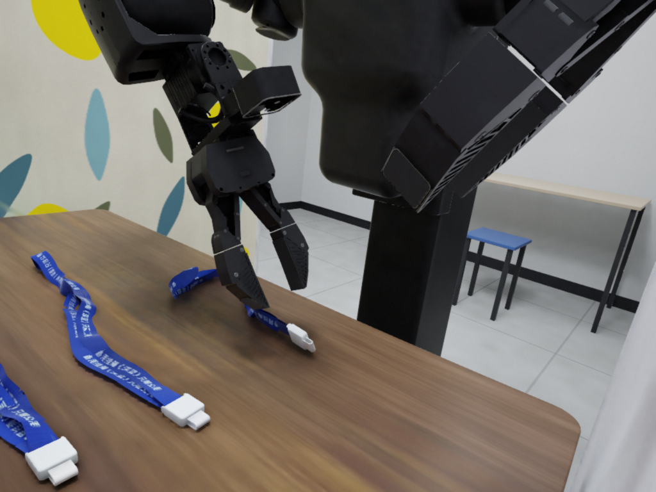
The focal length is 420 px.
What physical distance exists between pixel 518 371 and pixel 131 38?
199.4cm

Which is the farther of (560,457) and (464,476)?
(560,457)

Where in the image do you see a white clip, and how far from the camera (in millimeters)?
[295, 333], 485 millimeters

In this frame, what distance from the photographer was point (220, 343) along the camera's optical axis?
0.49m

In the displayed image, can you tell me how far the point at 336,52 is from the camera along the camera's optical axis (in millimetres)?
621

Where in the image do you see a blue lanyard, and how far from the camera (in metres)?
[81, 323], 0.489 metres

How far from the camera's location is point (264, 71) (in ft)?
1.23

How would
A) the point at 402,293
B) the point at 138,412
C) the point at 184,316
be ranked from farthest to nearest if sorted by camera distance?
the point at 402,293
the point at 184,316
the point at 138,412

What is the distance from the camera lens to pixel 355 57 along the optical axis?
599mm

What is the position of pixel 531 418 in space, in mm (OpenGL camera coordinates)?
(201, -170, -417)

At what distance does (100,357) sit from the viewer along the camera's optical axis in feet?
1.42

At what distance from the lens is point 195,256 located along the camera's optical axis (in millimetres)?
750

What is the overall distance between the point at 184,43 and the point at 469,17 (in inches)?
13.56

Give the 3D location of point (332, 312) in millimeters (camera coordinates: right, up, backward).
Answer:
(6, -94, -600)

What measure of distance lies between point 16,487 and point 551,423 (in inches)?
17.63

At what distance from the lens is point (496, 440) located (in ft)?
1.25

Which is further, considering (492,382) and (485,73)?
(492,382)

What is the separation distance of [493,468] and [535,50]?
0.33 metres

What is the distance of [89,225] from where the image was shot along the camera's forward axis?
0.85 meters
